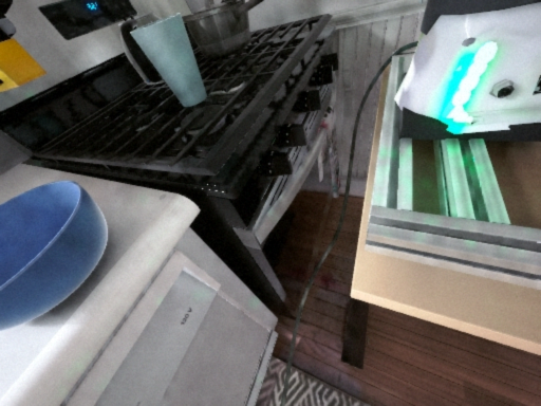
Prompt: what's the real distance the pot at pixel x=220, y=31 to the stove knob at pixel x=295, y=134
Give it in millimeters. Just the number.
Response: 403

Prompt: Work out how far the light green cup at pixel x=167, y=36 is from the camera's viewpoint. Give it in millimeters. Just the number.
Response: 322

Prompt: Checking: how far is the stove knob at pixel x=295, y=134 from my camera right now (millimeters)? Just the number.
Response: 432

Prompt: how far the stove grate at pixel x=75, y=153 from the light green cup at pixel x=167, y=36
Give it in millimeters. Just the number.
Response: 290

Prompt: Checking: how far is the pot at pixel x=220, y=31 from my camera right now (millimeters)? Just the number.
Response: 561

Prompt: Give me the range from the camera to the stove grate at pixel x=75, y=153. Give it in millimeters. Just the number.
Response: 403

